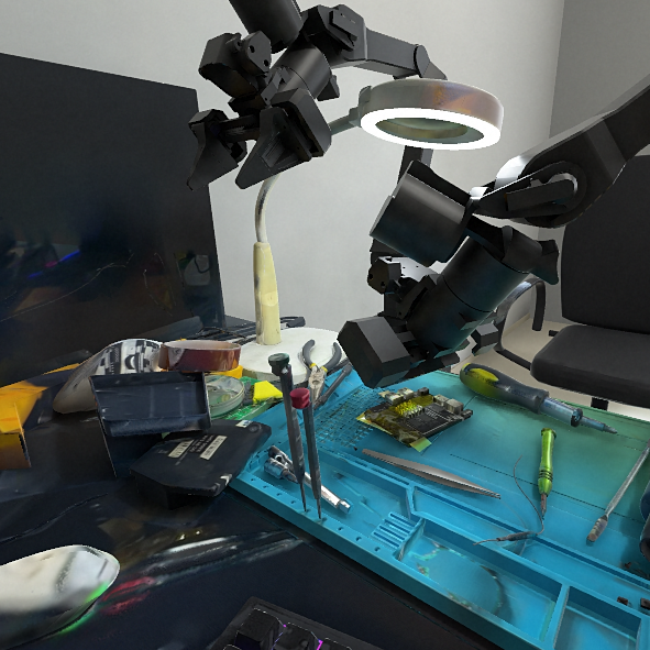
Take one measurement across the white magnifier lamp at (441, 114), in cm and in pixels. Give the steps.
Real size ~ 12.8 cm
Endpoints: (358, 104), (502, 122)
Apparent size = sqrt((502 - 358)**2 + (122 - 104)**2) = 145 px
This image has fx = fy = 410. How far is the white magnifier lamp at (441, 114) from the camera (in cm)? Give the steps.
Depth = focal length * real size / apparent size = 410 * 12.8 / 145 = 36.2 cm
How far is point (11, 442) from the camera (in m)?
0.360
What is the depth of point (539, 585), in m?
0.245
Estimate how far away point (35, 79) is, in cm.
47.0
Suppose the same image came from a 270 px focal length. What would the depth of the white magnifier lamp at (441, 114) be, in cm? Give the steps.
Depth = focal length * real size / apparent size = 270 * 12.8 / 145 = 23.8 cm
